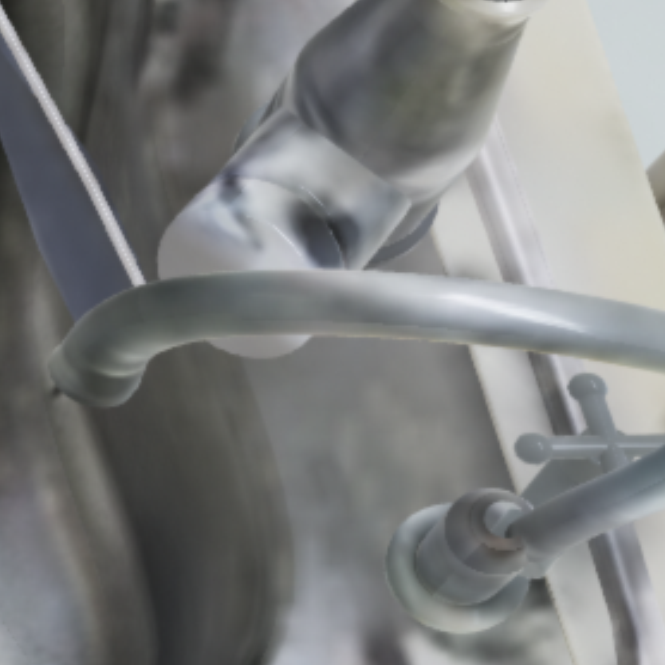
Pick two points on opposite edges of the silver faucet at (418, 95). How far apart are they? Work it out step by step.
True span: about 4.4 cm
Opposite edges: (320, 31), (485, 138)
Span in the image = sqrt((485 - 320)^2 + (138 - 31)^2) = 197 px
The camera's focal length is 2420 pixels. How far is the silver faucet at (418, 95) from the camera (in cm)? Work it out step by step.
Distance = focal length * true span / span in the image = 2420 * 4.4 / 197 = 54.1 cm
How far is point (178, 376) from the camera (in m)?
0.641
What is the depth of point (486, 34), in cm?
47.8
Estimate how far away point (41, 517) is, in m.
0.789
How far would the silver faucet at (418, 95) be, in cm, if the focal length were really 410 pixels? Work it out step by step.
Distance = focal length * true span / span in the image = 410 * 4.4 / 197 = 9.2 cm
